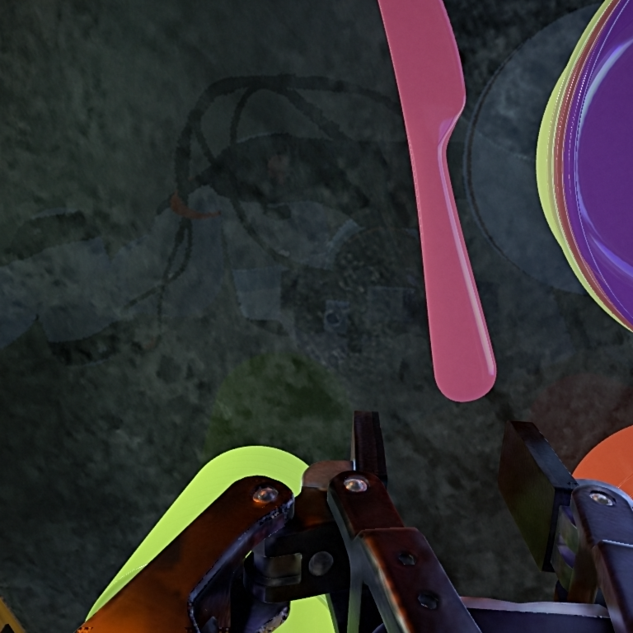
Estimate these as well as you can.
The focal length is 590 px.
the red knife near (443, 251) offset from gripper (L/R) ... right: 0.3 in
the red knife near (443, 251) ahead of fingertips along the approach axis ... 1.9 in
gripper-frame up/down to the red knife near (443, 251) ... up: 2.0 in
